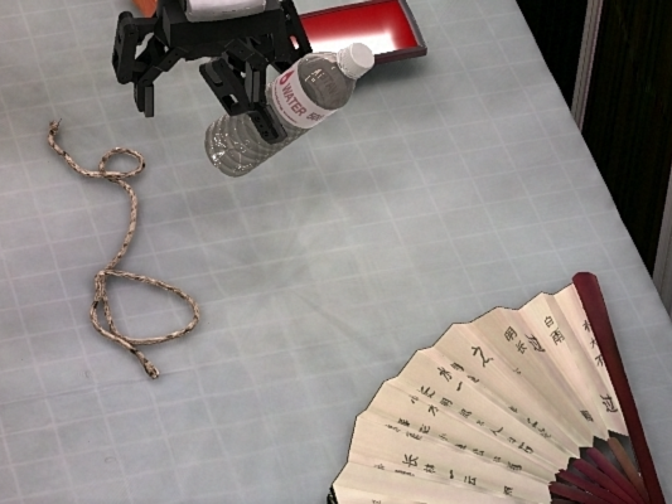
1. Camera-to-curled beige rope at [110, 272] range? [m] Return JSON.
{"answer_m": 2.67}
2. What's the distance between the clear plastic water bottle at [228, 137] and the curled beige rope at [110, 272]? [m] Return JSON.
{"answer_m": 0.17}
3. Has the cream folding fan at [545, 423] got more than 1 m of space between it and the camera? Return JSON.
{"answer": true}
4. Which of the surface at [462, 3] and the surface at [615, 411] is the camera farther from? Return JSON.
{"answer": "surface at [462, 3]"}
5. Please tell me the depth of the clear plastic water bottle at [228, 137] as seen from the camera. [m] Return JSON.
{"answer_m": 2.67}
